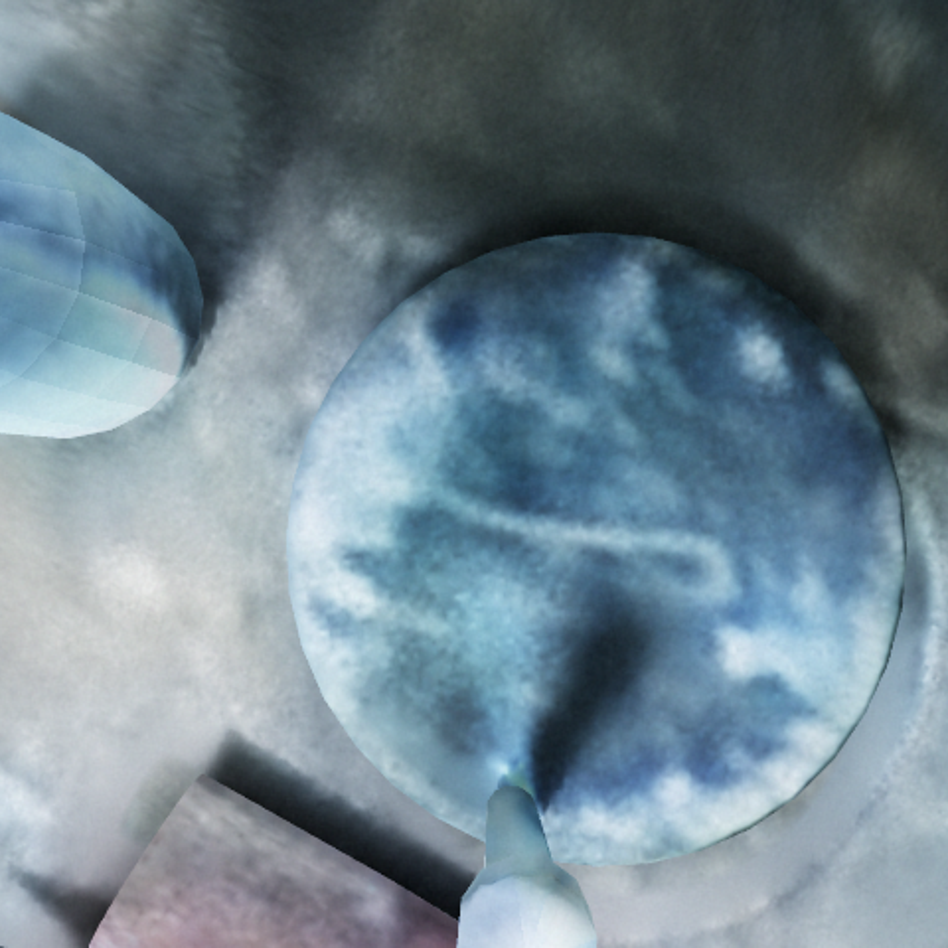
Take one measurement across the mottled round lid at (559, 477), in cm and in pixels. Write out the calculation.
Actual size ≈ 9.9 cm
Endpoints: (449, 270), (746, 829)
Size in pixels = √((746 - 449)² + (829 - 270)²) = 633 px
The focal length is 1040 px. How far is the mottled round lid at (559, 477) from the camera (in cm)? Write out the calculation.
Depth = focal length × actual size / size in pixels = 1040 × 9.9 / 633 = 16.3 cm
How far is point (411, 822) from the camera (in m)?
0.18
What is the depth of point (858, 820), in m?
0.18
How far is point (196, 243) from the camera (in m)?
0.18
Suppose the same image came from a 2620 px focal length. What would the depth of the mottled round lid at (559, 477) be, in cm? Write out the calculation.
Depth = focal length × actual size / size in pixels = 2620 × 9.9 / 633 = 41.0 cm
